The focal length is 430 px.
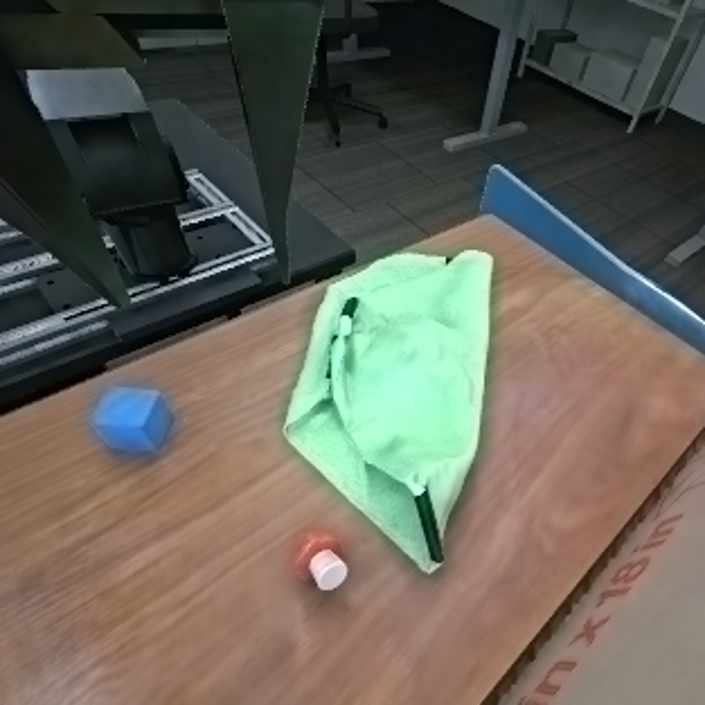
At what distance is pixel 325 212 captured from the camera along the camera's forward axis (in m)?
1.971

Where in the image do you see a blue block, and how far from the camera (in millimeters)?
[143, 413], 292 millimeters

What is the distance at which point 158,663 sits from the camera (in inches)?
8.64

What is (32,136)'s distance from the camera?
181mm

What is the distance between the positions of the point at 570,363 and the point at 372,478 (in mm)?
209

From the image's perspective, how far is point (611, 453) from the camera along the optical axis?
28.0 cm

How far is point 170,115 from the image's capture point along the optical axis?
799mm

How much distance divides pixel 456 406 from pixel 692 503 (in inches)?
6.42

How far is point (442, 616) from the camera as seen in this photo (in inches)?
8.53

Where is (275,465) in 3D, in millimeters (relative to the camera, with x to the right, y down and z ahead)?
(-38, 84, 294)

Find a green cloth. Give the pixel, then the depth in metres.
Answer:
(424, 404), 0.305 metres

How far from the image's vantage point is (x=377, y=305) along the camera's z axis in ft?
1.290

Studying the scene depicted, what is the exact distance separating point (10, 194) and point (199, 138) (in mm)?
653

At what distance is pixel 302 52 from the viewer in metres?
0.122

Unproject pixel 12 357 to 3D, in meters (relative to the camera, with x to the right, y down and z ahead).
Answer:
(-0.262, 0.020, 0.440)

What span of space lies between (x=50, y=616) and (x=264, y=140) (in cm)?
25.4
